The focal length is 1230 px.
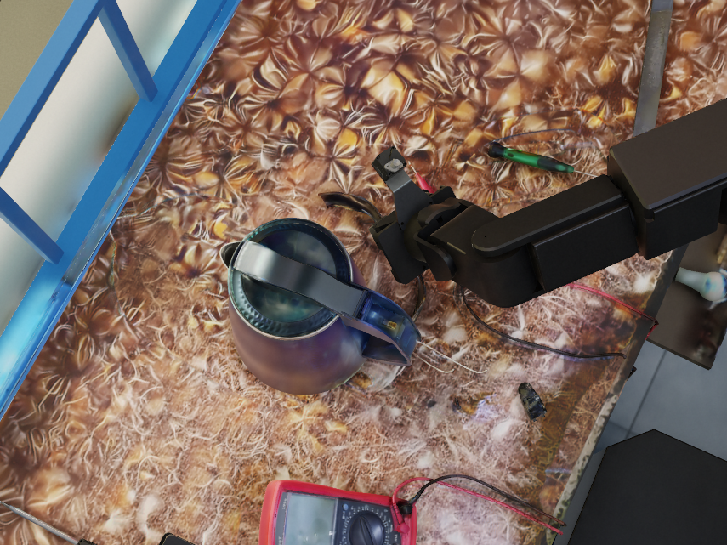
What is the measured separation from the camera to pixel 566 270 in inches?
47.21

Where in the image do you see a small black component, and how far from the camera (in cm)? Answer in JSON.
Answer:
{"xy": [531, 396], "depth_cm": 136.8}

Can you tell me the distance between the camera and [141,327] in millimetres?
1410

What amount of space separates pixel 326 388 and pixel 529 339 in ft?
0.775

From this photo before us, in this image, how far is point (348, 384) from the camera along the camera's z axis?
4.559ft

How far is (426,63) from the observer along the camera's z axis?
1482 mm

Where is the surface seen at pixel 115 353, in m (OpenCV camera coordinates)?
(-0.283, 0.092, 1.403)

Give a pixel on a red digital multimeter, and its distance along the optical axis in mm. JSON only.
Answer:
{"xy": [320, 512], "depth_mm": 1272}

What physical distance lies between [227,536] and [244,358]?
194 mm

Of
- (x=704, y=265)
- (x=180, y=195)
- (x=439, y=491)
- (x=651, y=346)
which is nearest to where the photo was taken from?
(x=439, y=491)

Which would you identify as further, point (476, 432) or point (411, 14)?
point (411, 14)

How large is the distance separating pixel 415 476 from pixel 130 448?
319 mm

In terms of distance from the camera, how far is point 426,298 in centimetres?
141.2

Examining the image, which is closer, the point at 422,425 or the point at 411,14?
the point at 422,425

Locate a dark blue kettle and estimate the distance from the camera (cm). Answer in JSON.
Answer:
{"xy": [305, 348], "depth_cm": 121.4}

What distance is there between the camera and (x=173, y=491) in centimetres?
136.5

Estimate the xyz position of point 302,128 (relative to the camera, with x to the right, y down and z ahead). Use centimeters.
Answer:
(-7.3, -17.1, 146.5)

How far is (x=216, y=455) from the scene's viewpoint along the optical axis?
4.505 feet

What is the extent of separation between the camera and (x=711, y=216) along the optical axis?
1.191 meters

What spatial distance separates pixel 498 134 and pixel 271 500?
51.1 cm

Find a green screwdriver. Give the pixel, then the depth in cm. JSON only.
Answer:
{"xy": [510, 153], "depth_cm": 143.5}
